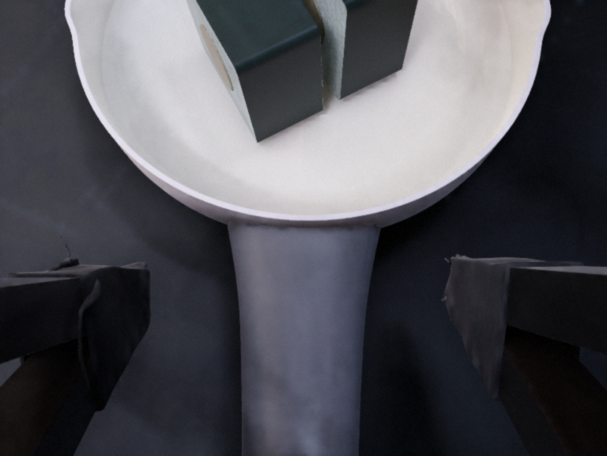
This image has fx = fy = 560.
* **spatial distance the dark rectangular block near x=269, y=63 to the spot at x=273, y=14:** 1.1 centimetres
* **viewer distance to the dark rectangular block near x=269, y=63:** 12.6 centimetres
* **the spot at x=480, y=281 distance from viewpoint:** 9.9 centimetres
